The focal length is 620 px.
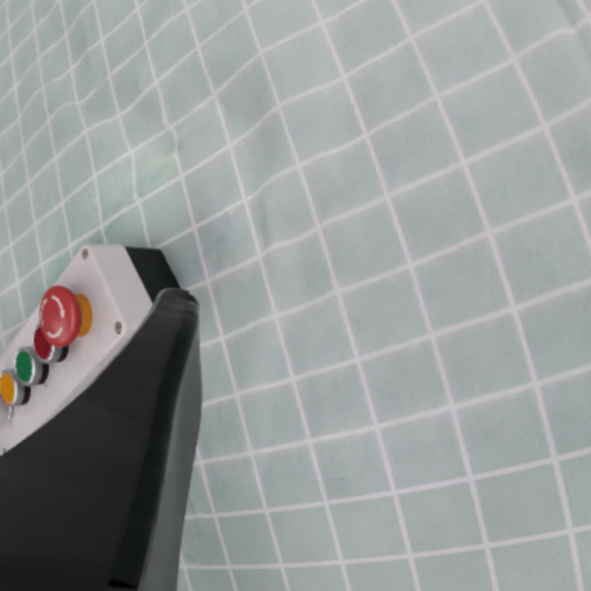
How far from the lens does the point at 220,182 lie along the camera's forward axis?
0.379m

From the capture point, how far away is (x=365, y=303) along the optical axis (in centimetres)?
32.5

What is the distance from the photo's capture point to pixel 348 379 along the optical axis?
1.088ft

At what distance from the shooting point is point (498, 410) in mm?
285

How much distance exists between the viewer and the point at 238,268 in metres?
0.373

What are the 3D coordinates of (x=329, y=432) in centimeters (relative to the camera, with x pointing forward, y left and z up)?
(33.9, -1.9, -7.6)

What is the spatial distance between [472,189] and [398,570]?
205mm

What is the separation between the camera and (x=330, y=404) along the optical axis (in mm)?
338

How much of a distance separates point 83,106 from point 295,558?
1.219ft

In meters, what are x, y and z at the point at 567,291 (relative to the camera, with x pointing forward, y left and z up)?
(0.266, -0.126, 0.002)

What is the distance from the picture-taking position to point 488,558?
0.286 metres

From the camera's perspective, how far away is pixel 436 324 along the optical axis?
303 millimetres

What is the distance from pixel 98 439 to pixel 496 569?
0.286 metres

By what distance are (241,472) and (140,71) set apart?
29.0 cm

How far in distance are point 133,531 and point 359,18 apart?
1.082 feet

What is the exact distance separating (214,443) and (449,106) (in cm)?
24.8

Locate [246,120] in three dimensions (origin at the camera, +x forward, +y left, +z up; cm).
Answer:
(36.6, 2.9, 10.7)

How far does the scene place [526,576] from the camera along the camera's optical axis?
0.274 m
